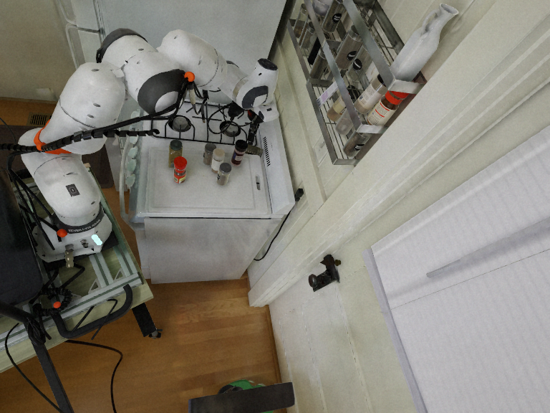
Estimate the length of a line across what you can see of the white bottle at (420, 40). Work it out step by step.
Real size ~ 5.3 cm
Endpoints: (411, 34), (435, 50)
Apparent size = sqrt((435 - 411)**2 + (50 - 34)**2) = 29 px
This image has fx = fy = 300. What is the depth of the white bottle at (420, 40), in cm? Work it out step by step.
Distance = focal length * real size / apparent size = 300 * 5.3 / 29 = 54.8 cm
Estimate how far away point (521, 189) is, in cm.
54.8
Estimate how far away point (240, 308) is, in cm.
193.3
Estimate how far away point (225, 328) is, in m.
1.850
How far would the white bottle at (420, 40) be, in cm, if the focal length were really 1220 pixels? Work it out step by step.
Distance = focal length * real size / apparent size = 1220 * 5.3 / 29 = 223.0 cm
